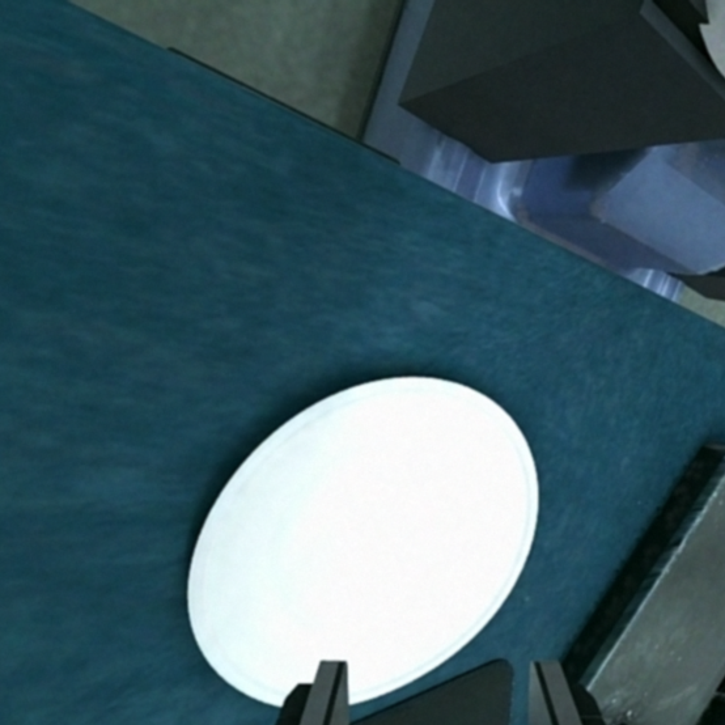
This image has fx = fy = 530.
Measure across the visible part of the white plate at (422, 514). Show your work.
Physical size ≈ 20.6 cm
Edges: (226, 681), (499, 408)
Size in pixels = √((499 − 226)² + (681 − 408)²) = 386 px
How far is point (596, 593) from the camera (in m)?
0.436
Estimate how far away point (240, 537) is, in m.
0.265
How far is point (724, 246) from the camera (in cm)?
66.5
